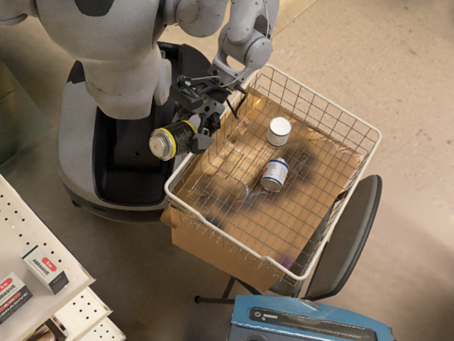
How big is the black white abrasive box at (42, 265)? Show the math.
True size ≈ 11.6 cm
Endpoints: (26, 249), (63, 287)
Size in pixels = √((63 - 26)² + (287 - 249)²) = 53 px
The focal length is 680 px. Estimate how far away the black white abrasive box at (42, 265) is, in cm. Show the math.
Depth = focal length · true size / size in pixels = 680 · 11.6 / 53 = 148.8 cm
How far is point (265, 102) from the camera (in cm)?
220.9
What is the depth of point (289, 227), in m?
2.008
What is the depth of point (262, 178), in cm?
202.5
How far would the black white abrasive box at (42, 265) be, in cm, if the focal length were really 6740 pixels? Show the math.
Depth = focal length · true size / size in pixels = 6740 · 11.6 / 53 = 1475.2 cm
